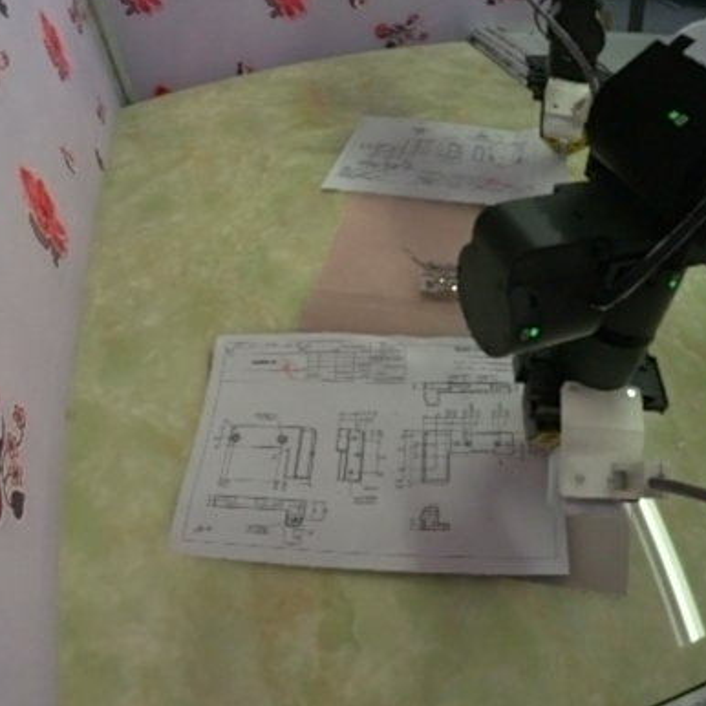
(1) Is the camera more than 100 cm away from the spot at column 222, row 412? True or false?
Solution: false
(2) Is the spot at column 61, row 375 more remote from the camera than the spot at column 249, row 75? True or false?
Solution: false
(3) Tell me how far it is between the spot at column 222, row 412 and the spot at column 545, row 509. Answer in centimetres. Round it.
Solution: roughly 28 cm
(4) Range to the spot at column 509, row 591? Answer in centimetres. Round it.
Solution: roughly 36 cm
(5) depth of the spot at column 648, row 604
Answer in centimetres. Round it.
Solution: roughly 34 cm
